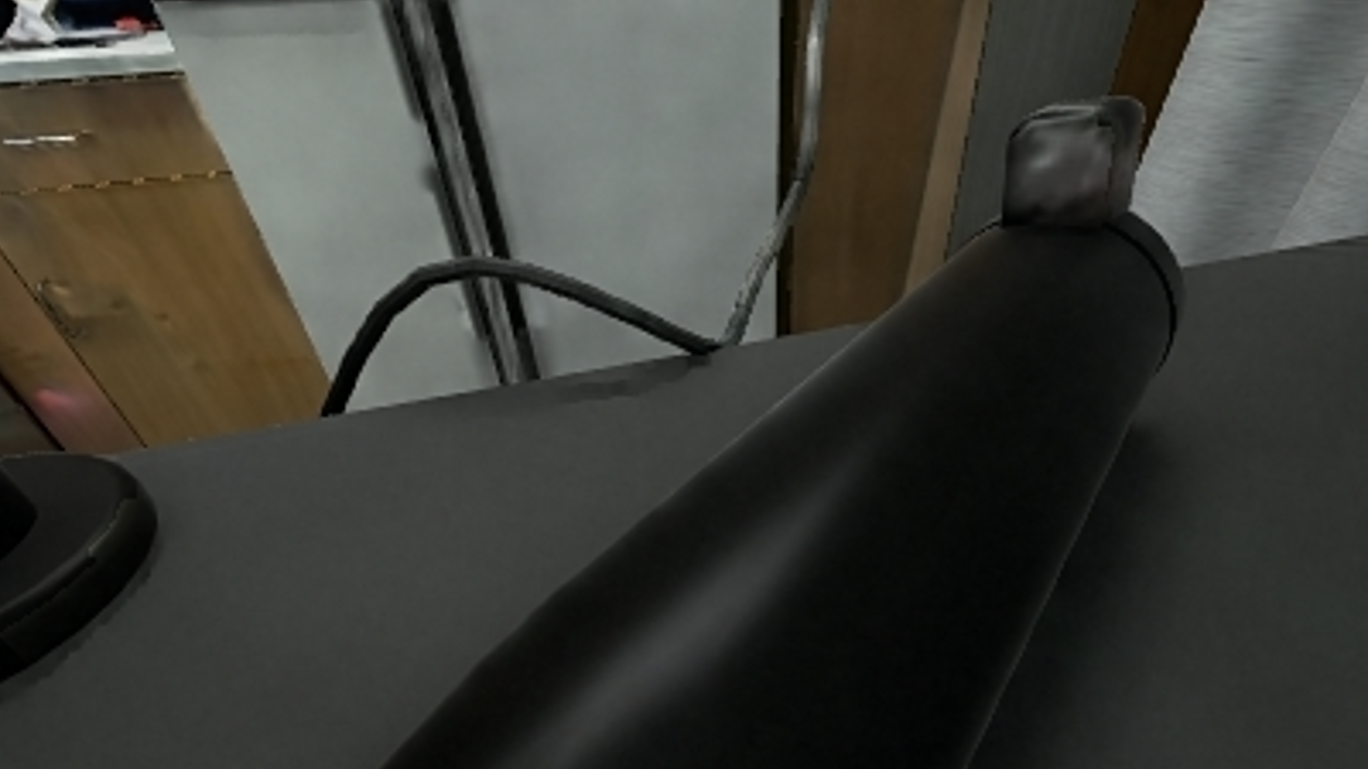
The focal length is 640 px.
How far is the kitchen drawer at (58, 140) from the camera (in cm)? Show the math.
Actual size ≈ 16.0 cm
Opposite edges: (54, 82), (62, 187)
Size in pixels = √((62 − 54)² + (187 − 82)²) = 105 px
Distance from the camera = focal length × actual size / size in pixels = 640 × 16.0 / 105 = 97.5 cm
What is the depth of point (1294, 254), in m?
0.19
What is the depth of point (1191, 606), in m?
0.09
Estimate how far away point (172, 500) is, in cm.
11.6
